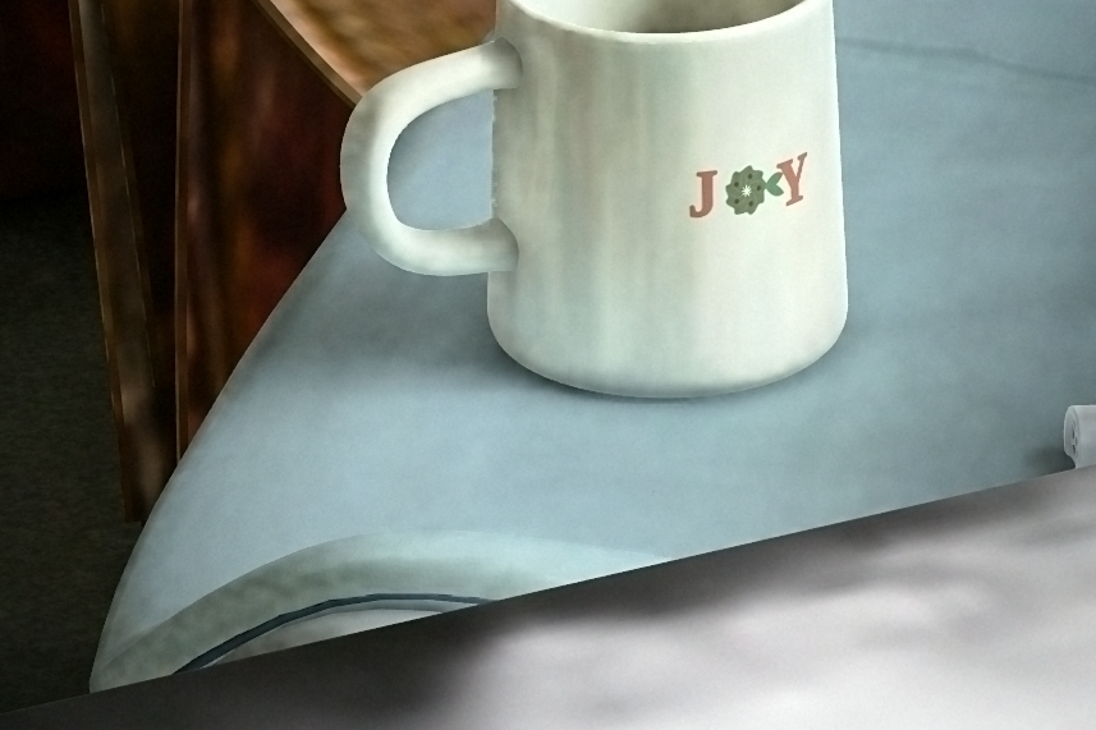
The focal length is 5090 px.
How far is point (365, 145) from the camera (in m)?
1.32
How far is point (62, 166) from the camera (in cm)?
301.5
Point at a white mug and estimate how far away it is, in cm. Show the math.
Position in the image: (661, 63)
Opposite edges: (340, 175), (839, 149)
Size in the image = √((839 - 340)² + (175 - 149)²) = 500 px
Real size ≈ 13.3 cm
Distance = focal length · real size / size in the image = 5090 · 13.3 / 500 = 135.4 cm
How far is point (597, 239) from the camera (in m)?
1.33
